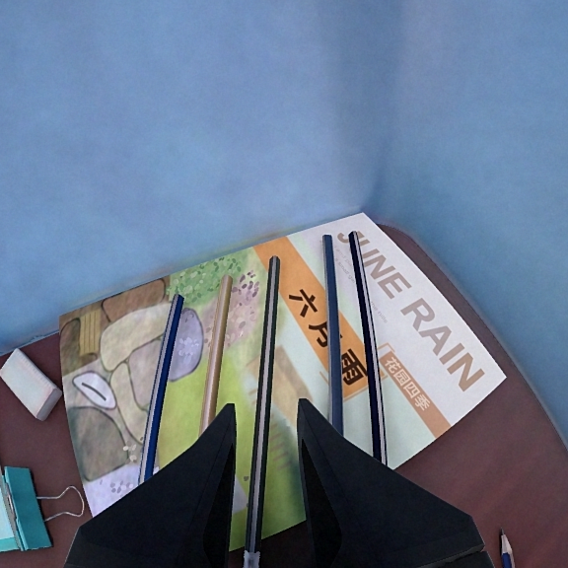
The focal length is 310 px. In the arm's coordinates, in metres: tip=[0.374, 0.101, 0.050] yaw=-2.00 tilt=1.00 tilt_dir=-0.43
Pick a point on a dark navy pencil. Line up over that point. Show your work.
Dark navy pencil: pixel (377, 426)
Spot straight below the gripper: (266, 430)
Gap right in the image ≈ 0.055 m
Gap up in the image ≈ -0.001 m
Image right, in the arm's axes = (cos(yaw), sin(yaw)) = (cos(-2.00), sin(-2.00)) = (-0.416, -0.909)
Image up, in the arm's axes = (-sin(yaw), cos(yaw)) = (0.909, -0.416)
Move = gap right · image right + gap up · image up = 0.055 · (-0.416, -0.909) + (-0.001) · (0.909, -0.416) = (-0.024, -0.050) m
New position = tip + move = (0.374, 0.101) + (-0.024, -0.050) = (0.350, 0.051) m
Distance to move = √((-0.024)² + (-0.050)²) = 0.055 m
Lined up before moving (within 0.02 m)? 0.055 ≥ 0.02, so no
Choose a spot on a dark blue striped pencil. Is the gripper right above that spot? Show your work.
Dark blue striped pencil: pixel (330, 293)
Spot straight below the gripper: (266, 430)
Gap right in the image ≈ 0.039 m
Gap up in the image ≈ 0.078 m
Image right, in the arm's axes = (cos(yaw), sin(yaw)) = (cos(-2.00), sin(-2.00)) = (-0.416, -0.909)
Image up, in the arm's axes = (-sin(yaw), cos(yaw)) = (0.909, -0.416)
Move = gap right · image right + gap up · image up = 0.039 · (-0.416, -0.909) + 0.078 · (0.909, -0.416) = (0.055, -0.068) m
New position = tip + move = (0.374, 0.101) + (0.055, -0.068) = (0.429, 0.033) m
Distance to move = √(0.055² + (-0.068)²) = 0.087 m
Lined up (within 0.02 m)? 0.087 ≥ 0.02, so no
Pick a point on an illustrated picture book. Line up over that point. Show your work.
Illustrated picture book: pixel (447, 370)
Spot straight below the gripper: (266, 430)
Gap right in the image ≈ 0.105 m
Gap up in the image ≈ 0.025 m
Image right, in the arm's axes = (cos(yaw), sin(yaw)) = (cos(-2.00), sin(-2.00)) = (-0.416, -0.909)
Image up, in the arm's axes = (-sin(yaw), cos(yaw)) = (0.909, -0.416)
Move = gap right · image right + gap up · image up = 0.105 · (-0.416, -0.909) + 0.025 · (0.909, -0.416) = (-0.021, -0.106) m
New position = tip + move = (0.374, 0.101) + (-0.021, -0.106) = (0.353, -0.005) m
Distance to move = √((-0.021)² + (-0.106)²) = 0.108 m
Lined up before moving (within 0.02 m)? 0.108 ≥ 0.02, so no
